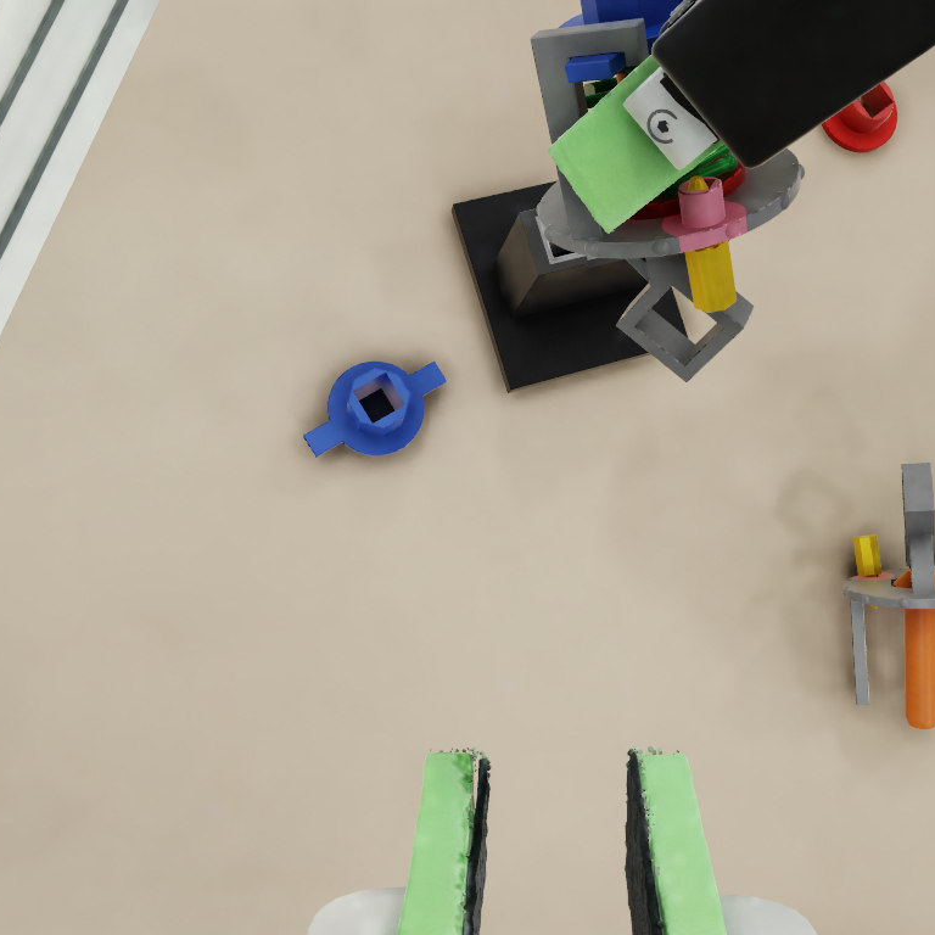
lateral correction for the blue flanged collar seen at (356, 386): left
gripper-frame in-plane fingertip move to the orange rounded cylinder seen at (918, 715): 6 inches to the right and 6 inches down
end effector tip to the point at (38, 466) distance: 12 inches
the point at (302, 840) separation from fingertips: 11 inches
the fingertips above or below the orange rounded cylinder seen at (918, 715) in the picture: below
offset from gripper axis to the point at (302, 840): 4 inches to the left and 7 inches down
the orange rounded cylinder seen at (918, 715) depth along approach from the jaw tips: 10 inches
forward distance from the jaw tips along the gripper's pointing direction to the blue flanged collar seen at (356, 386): 10 inches
